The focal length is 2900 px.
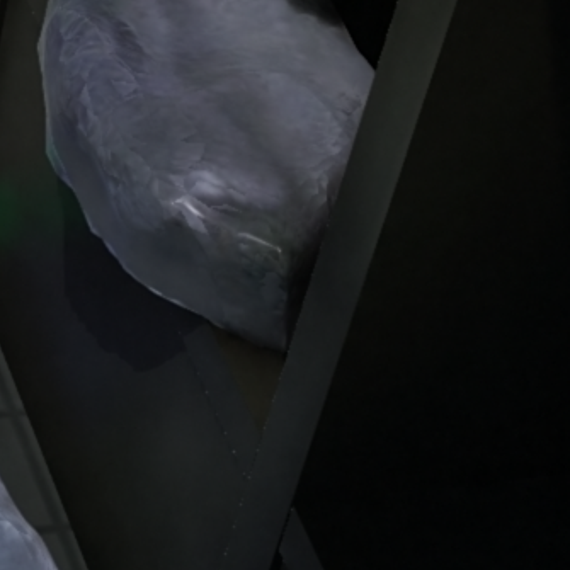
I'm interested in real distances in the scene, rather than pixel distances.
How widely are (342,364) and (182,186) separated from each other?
73 mm

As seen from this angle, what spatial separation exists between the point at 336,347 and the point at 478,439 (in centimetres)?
6.0

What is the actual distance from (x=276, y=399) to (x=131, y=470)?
12.1cm

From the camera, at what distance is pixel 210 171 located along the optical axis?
0.756m

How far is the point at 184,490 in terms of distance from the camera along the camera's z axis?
0.815m

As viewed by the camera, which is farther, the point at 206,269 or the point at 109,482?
the point at 109,482

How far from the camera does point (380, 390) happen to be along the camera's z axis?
0.720 meters

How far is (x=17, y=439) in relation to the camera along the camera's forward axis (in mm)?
931

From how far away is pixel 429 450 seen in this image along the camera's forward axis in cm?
74.4

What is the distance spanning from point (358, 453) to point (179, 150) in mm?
94

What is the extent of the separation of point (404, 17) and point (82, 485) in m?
0.280

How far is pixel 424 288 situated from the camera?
0.699 meters

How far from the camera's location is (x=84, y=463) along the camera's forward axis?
89.2cm

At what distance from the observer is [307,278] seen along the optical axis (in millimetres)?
764

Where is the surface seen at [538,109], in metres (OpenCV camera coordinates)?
(0.058, -0.040, 0.669)

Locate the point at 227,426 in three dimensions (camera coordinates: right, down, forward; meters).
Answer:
(-0.015, 0.038, 0.776)

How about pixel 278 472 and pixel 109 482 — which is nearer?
pixel 278 472

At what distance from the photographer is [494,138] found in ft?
2.200

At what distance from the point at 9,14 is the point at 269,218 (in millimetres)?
205

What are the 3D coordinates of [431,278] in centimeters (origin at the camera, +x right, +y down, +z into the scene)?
(3.5, -0.2, 69.7)
